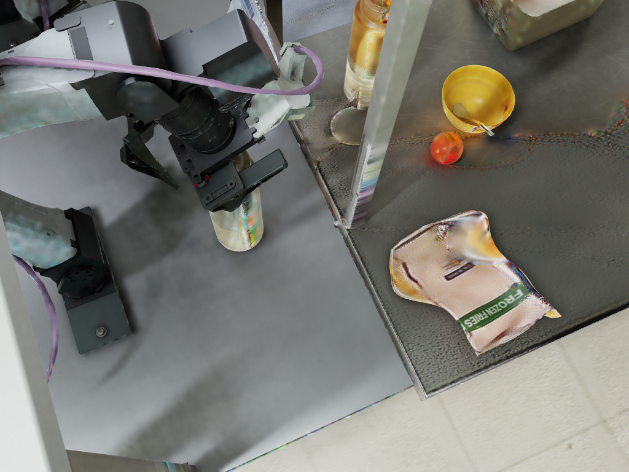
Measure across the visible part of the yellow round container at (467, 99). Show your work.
Physical size ≈ 10.9 cm
Edge pixels: (442, 99), (514, 99)
Size in pixels = 514 - 442 = 72 px
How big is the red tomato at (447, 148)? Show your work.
Physical size ≈ 5.0 cm
Edge pixels: (447, 131), (447, 164)
Size in pixels = 164 - 131 = 33 px
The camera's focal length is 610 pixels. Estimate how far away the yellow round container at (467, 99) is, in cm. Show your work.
Distance from the camera = focal length * physical size / size in pixels = 610 * 10.9 / 72 = 92.3 cm
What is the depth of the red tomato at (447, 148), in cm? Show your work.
Distance from the camera = focal length * physical size / size in pixels = 610 * 5.0 / 33 = 92.4 cm
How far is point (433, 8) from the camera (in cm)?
107.3
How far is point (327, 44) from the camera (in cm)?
103.7
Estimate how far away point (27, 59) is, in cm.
46.3
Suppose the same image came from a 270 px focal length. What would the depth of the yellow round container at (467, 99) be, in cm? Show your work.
Distance from the camera = focal length * physical size / size in pixels = 270 * 10.9 / 72 = 40.9 cm
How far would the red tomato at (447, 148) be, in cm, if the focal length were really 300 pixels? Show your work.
Distance from the camera = focal length * physical size / size in pixels = 300 * 5.0 / 33 = 45.5 cm
